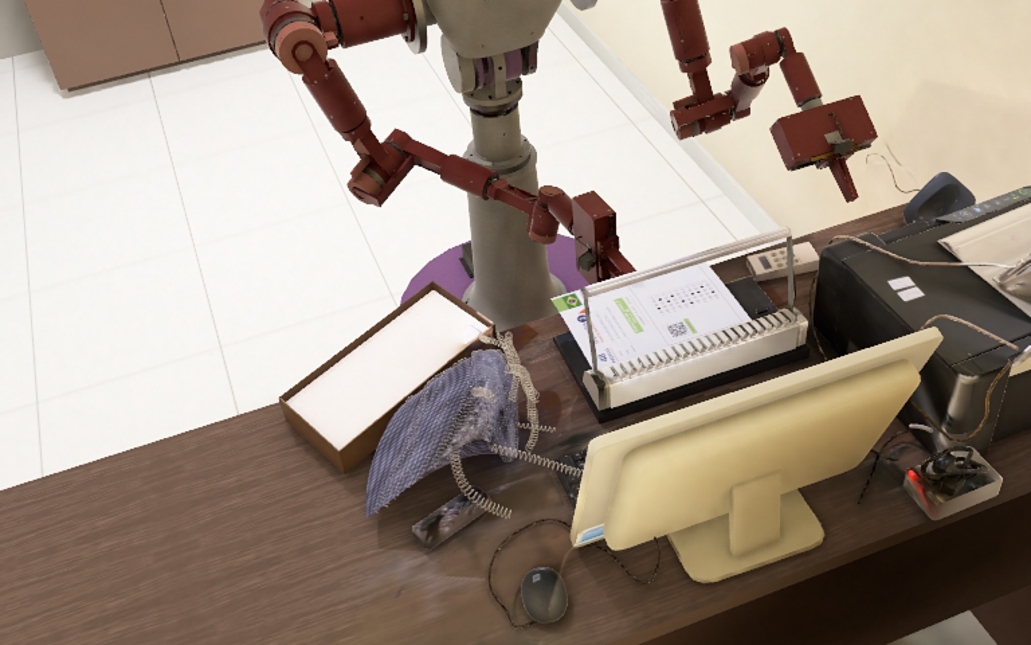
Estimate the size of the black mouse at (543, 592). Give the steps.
Real span ≈ 7.6 cm
Opposite edges: (538, 567), (549, 622)
Apparent span = √((549 - 538)² + (622 - 567)²) = 56 px
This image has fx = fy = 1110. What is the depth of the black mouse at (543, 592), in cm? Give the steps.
Depth = focal length × real span / apparent span = 1110 × 7.6 / 56 = 150.6 cm
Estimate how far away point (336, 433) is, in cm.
165.2
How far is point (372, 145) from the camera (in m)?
2.174
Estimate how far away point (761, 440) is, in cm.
128.8
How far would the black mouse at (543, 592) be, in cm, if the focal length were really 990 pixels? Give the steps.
Depth = focal length × real span / apparent span = 990 × 7.6 / 56 = 134.4 cm
